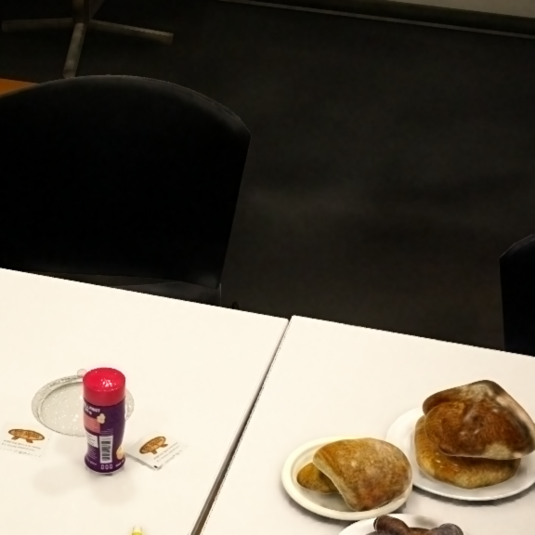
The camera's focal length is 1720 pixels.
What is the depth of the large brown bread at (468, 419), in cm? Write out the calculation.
Physical span ≈ 12.3 cm
Opposite edges: (425, 419), (532, 419)
Span in the image = 532 − 425 = 107 px
Distance from the camera = focal length × physical span ÷ span in the image = 1720 × 12.3 ÷ 107 = 197.7 cm
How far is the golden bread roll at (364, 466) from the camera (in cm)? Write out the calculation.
Physical span ≈ 8.8 cm
Opposite edges: (342, 439), (392, 499)
Span in the image = √((392 − 342)² + (499 − 439)²) = 78 px
Distance from the camera = focal length × physical span ÷ span in the image = 1720 × 8.8 ÷ 78 = 194.1 cm
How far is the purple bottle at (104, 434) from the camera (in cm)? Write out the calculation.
Physical span ≈ 4.4 cm
Opposite edges: (85, 434), (123, 434)
Span in the image = 123 − 85 = 38 px
Distance from the camera = focal length × physical span ÷ span in the image = 1720 × 4.4 ÷ 38 = 199.2 cm
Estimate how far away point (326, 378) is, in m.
2.171
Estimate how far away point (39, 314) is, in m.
2.289
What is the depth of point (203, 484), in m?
1.984
